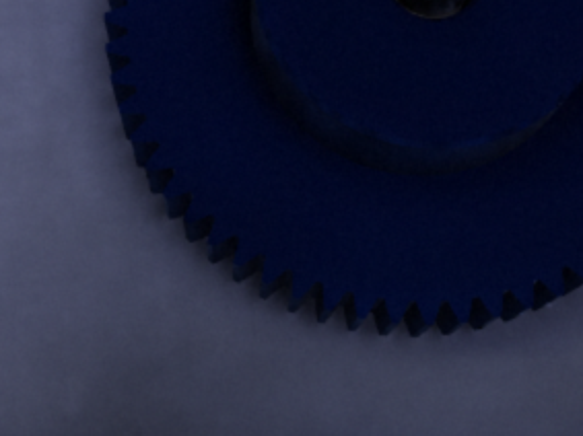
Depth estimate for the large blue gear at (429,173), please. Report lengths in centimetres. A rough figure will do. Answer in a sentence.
The distance between the lens and the large blue gear at (429,173) is 13 cm.
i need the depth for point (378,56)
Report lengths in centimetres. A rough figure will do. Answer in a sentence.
Point (378,56) sits 12 cm from the camera.
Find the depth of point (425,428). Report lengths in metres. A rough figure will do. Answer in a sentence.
In camera coordinates, point (425,428) has a depth of 0.14 m.
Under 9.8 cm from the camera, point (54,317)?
nope
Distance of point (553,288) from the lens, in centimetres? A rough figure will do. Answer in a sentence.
The range from the camera to point (553,288) is 13 cm.
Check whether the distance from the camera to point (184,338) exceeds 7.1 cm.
yep
